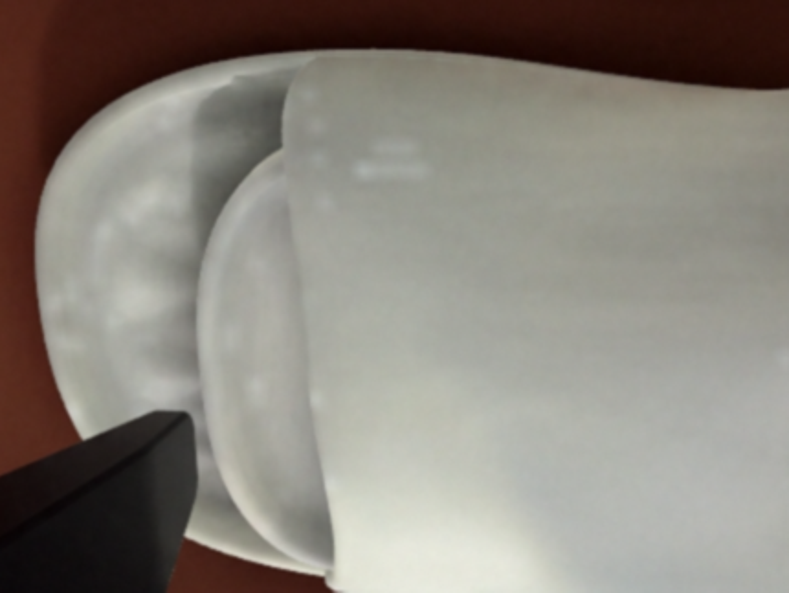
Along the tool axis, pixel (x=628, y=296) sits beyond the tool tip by 0.016 meters.
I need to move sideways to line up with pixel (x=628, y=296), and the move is 0.008 meters right.
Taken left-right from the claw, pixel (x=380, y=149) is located 0.024 meters left.
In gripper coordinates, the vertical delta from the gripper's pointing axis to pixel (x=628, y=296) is 0.015 meters up.
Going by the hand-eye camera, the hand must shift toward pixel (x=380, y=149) up.
